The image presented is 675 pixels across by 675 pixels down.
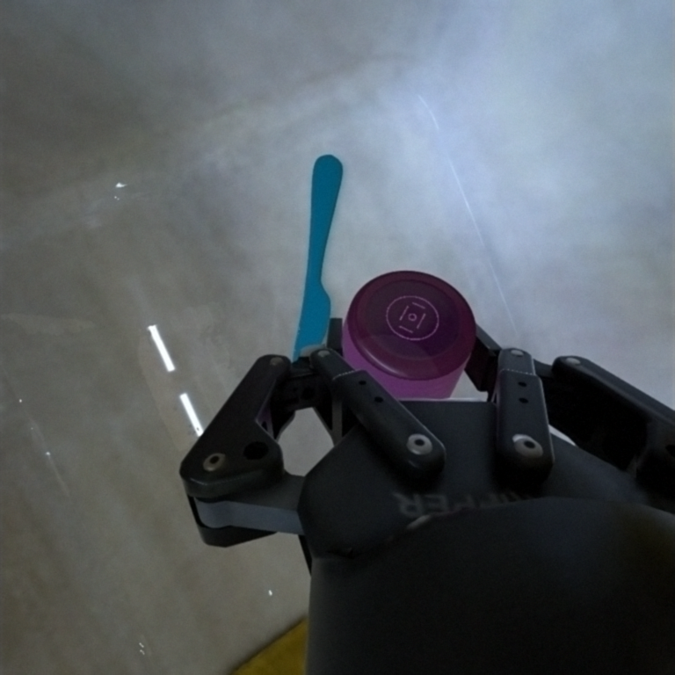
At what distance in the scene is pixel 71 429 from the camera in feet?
0.73

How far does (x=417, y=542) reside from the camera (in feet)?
0.13

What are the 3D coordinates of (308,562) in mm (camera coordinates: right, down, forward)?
(-7, 52, 70)

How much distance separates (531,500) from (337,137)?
0.902 feet

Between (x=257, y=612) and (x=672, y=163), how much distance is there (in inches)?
15.22

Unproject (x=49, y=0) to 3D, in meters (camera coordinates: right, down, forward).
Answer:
(-0.126, -0.147, 0.133)

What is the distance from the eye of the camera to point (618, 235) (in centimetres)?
17.7

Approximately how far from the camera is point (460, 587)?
0.03 meters

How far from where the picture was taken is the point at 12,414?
0.700ft

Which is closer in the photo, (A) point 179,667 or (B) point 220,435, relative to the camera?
(B) point 220,435

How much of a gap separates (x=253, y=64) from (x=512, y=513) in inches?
10.00

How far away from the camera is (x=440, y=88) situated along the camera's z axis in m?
0.23

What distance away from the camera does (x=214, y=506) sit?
2.89 inches

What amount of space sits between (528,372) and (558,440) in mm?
30

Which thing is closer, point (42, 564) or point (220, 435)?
point (220, 435)

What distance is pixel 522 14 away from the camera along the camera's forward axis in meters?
0.17

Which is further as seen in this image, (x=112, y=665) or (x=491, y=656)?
(x=112, y=665)
